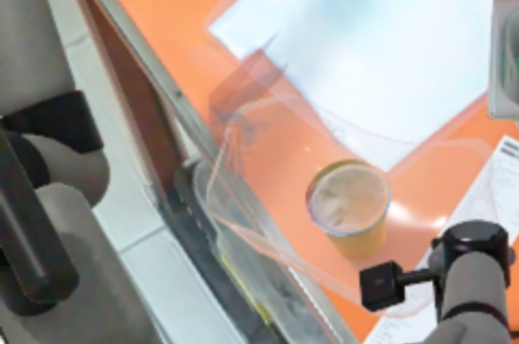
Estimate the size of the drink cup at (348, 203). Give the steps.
Real span ~ 11.7 cm
Endpoints: (348, 159), (348, 260)
Apparent span = 260 - 159 = 101 px
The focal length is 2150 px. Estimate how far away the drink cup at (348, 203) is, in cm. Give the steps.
Distance from the camera = focal length * real span / apparent span = 2150 * 11.7 / 101 = 249.1 cm
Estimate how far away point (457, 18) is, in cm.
252.3
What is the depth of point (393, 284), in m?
2.180
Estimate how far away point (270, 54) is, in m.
2.532
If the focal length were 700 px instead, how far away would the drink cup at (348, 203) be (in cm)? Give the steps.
Distance from the camera = focal length * real span / apparent span = 700 * 11.7 / 101 = 81.1 cm
